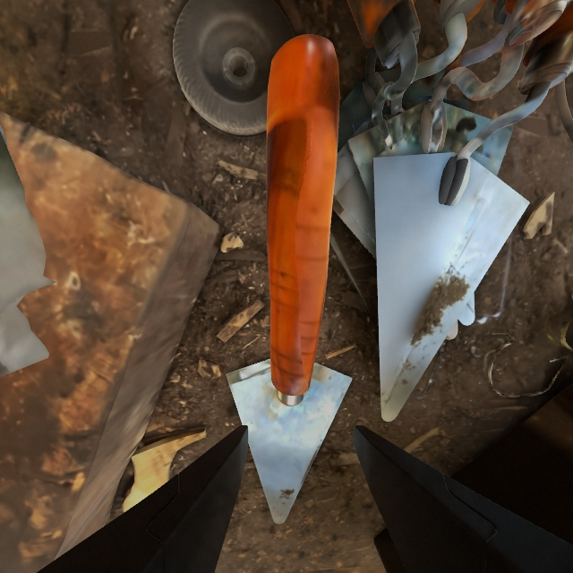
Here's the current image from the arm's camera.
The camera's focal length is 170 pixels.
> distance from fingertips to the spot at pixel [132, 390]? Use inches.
About 4.8in
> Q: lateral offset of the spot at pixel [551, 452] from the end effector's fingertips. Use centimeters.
23.7cm to the right
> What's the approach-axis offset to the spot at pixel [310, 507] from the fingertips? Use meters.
About 0.123m
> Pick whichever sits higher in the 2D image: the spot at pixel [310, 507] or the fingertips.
The fingertips
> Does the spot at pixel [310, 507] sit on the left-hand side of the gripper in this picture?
No
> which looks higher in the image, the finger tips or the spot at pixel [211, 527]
The finger tips
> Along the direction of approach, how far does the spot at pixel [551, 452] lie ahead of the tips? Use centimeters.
About 7.7cm
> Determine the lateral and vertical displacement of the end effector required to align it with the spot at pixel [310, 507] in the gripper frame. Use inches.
0.8in to the right, 7.6in down
